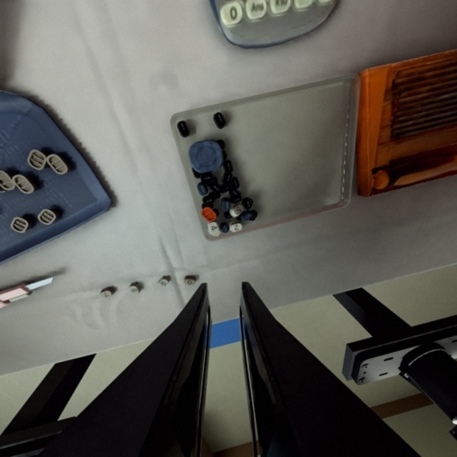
What is the cream button seen at (6,184)'s position relative to the fingertips, in the tool frame?
[a] 13.8 cm right / 5.5 cm down / 4.1 cm forward
[b] 13.8 cm left / 5.5 cm down / 4.1 cm forward
[c] 13.8 cm right / 5.5 cm up / 4.1 cm forward
[d] 13.8 cm left / 5.5 cm up / 4.1 cm forward
d
For alignment with pixel (428,28), what lateral step should the arm take?
[a] 13.6 cm left
[b] 13.6 cm right
b
how much up/down does the arm need to go, in the gripper's frame, to face pixel (428,28) straight on
[a] 14.6 cm up
[b] 14.6 cm down
a
